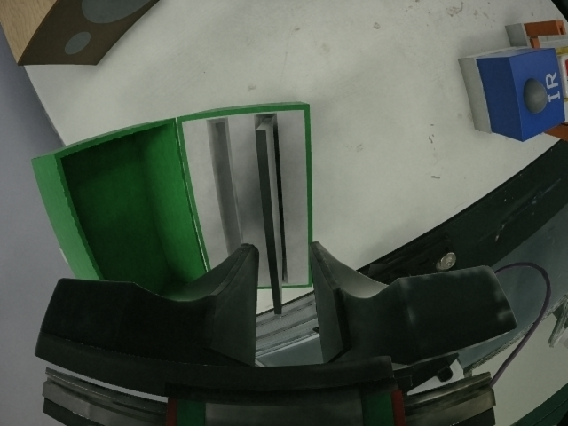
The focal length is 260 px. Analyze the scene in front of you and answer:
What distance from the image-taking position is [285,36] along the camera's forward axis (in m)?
0.201

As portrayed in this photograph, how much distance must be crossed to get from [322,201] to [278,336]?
23.6 centimetres

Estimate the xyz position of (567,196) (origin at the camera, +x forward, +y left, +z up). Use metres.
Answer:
(0.262, -0.511, 0.030)

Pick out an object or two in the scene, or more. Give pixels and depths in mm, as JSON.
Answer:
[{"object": "blue box", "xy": [530, 67], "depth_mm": 129}]

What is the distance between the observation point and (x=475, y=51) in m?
0.192

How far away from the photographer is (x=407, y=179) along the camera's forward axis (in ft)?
0.857

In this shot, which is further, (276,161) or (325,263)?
(276,161)

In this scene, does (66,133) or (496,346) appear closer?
(66,133)

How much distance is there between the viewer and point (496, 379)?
15.5 centimetres

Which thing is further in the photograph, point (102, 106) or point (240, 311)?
point (102, 106)

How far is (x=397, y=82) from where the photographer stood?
217mm

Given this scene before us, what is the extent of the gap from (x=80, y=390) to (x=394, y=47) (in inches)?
11.69

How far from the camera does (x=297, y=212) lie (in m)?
0.176

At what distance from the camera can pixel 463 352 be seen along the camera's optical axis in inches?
17.03

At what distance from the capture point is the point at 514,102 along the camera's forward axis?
0.493ft

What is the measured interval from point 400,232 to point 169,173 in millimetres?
258

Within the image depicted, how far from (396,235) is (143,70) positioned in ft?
1.110

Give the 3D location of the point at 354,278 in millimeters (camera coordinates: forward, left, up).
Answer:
(86, -24, -23)
